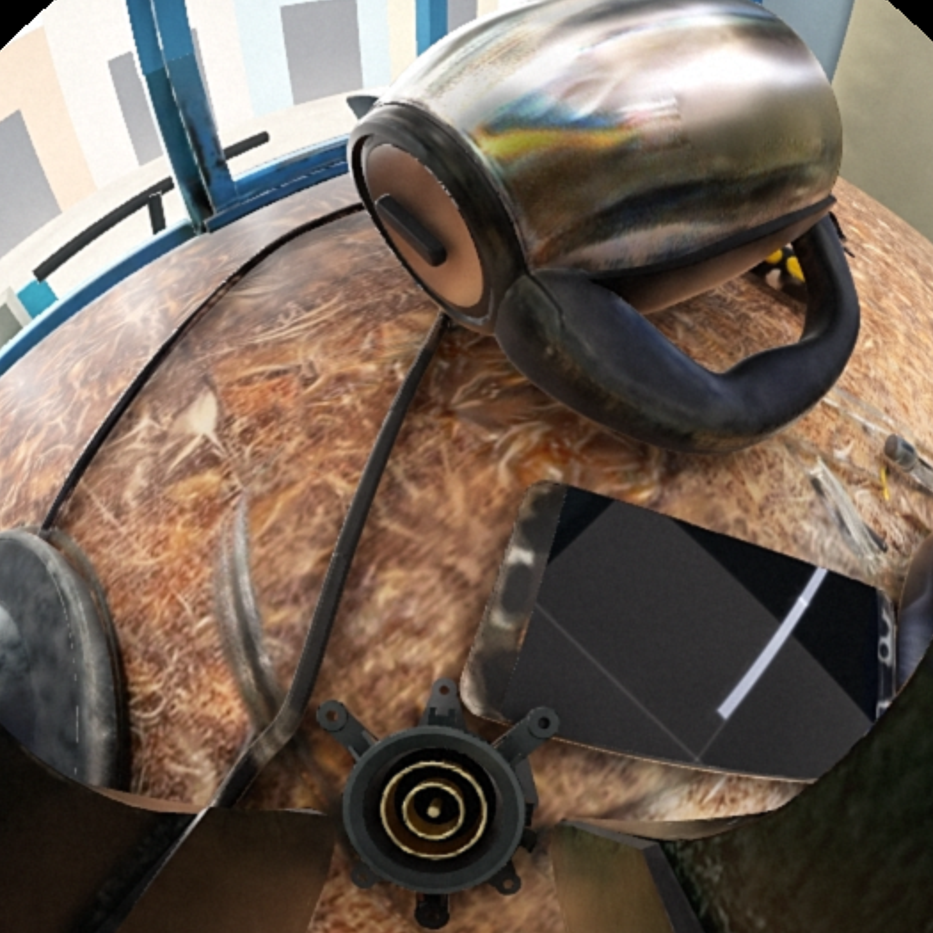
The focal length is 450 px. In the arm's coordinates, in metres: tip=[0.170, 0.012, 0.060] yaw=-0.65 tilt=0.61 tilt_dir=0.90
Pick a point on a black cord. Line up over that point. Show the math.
Black cord: at (343, 567)
Spot straight below the gripper: (436, 815)
Offset right in the picture ≈ -0.027 m
Offset up in the picture ≈ 0.064 m
Picture right, in the arm's axes = (cos(yaw), sin(yaw)) = (cos(-0.65), sin(-0.65)) = (0.796, -0.605)
Picture up, in the arm's axes = (-sin(yaw), cos(yaw)) = (0.605, 0.796)
Move = offset right × picture right + offset up × picture up = -0.027 × (0.796, -0.605) + 0.064 × (0.605, 0.796) = (0.017, 0.067) m
New position = tip + move = (0.170, 0.012) + (0.017, 0.067) = (0.187, 0.079) m
Length of the move = √(0.017² + 0.067²) = 0.069 m
Lined up before the move (within 0.02 m)? 0.069 ≥ 0.02, so no
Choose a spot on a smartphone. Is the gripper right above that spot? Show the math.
Smartphone: at (685, 692)
Spot straight below the gripper: (436, 815)
Offset right in the picture ≈ 0.064 m
Offset up in the picture ≈ 0.026 m
Picture right, in the arm's axes = (cos(yaw), sin(yaw)) = (cos(-0.65), sin(-0.65)) = (0.796, -0.605)
Picture up, in the arm's axes = (-sin(yaw), cos(yaw)) = (0.605, 0.796)
Move = offset right × picture right + offset up × picture up = 0.064 × (0.796, -0.605) + 0.026 × (0.605, 0.796) = (0.067, -0.018) m
New position = tip + move = (0.170, 0.012) + (0.067, -0.018) = (0.237, -0.006) m
Length of the move = √(0.067² + (-0.018)²) = 0.069 m
Lined up (within 0.02 m)? 0.069 ≥ 0.02, so no
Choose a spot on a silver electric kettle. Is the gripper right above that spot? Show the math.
Silver electric kettle: at (708, 109)
Spot straight below the gripper: (436, 815)
Offset right in the picture ≈ 0.074 m
Offset up in the picture ≈ 0.157 m
Picture right, in the arm's axes = (cos(yaw), sin(yaw)) = (cos(-0.65), sin(-0.65)) = (0.796, -0.605)
Picture up, in the arm's axes = (-sin(yaw), cos(yaw)) = (0.605, 0.796)
Move = offset right × picture right + offset up × picture up = 0.074 × (0.796, -0.605) + 0.157 × (0.605, 0.796) = (0.154, 0.080) m
New position = tip + move = (0.170, 0.012) + (0.154, 0.080) = (0.324, 0.092) m
Length of the move = √(0.154² + 0.080²) = 0.174 m
Lined up (within 0.02 m)? 0.174 ≥ 0.02, so no
